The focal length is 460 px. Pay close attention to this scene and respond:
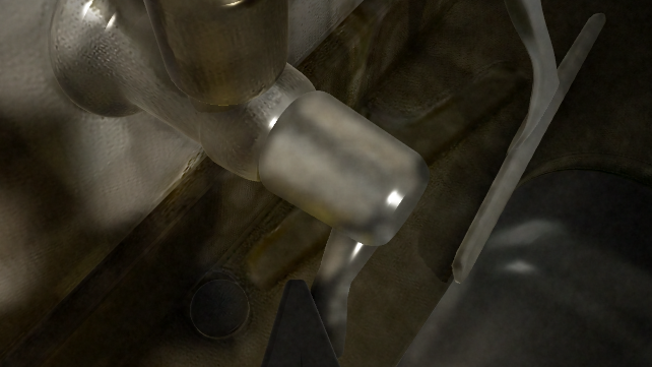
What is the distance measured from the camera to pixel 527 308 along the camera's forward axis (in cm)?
39.4

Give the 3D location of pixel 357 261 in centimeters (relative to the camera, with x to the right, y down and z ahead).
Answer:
(0.7, 1.9, 11.0)

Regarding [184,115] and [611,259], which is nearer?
[184,115]

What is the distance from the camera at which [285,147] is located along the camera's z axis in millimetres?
101

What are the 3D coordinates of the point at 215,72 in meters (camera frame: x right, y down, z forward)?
(-0.021, -0.021, 0.088)

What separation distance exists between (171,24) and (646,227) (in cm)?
36.1

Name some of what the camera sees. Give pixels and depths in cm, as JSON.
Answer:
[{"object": "dark grey bottle cap", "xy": [207, 311], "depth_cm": 23.1}]

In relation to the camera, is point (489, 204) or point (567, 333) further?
point (567, 333)

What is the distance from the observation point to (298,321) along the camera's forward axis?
0.328 feet

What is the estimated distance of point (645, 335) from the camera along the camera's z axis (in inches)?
15.10

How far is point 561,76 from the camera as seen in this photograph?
303mm

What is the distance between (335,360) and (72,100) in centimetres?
9.8

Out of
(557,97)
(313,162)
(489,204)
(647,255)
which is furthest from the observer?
(647,255)

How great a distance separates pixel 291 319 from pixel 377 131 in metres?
0.04

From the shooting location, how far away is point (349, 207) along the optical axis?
9.8cm

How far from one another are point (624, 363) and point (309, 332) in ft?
1.25

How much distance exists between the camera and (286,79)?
0.350 ft

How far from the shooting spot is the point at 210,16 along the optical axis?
3.00 inches
